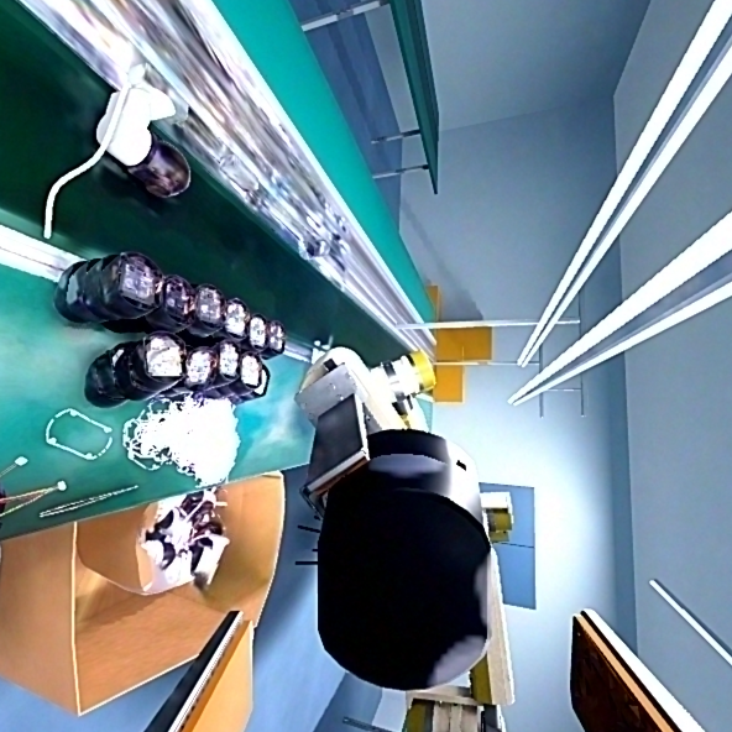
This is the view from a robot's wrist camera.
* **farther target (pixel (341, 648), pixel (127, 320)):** pixel (127, 320)
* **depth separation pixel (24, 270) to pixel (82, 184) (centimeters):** 7.4
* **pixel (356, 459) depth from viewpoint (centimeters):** 12.7
